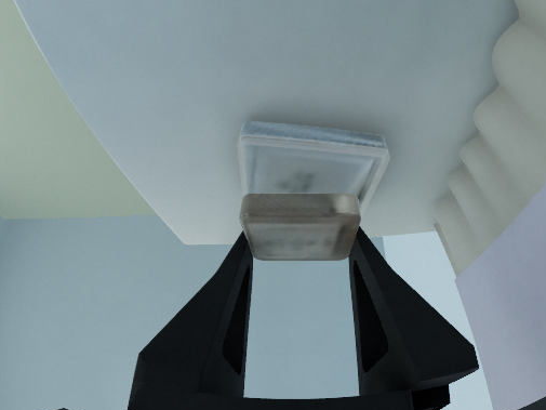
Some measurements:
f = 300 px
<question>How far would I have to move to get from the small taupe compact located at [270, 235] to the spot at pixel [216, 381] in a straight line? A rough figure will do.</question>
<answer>6 cm</answer>
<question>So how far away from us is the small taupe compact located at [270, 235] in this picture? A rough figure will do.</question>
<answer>11 cm</answer>
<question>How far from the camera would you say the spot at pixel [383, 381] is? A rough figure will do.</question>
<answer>8 cm</answer>
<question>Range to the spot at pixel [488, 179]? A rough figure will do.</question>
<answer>13 cm</answer>
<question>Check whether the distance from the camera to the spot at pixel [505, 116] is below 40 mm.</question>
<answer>no</answer>
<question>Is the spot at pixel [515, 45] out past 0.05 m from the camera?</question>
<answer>yes</answer>
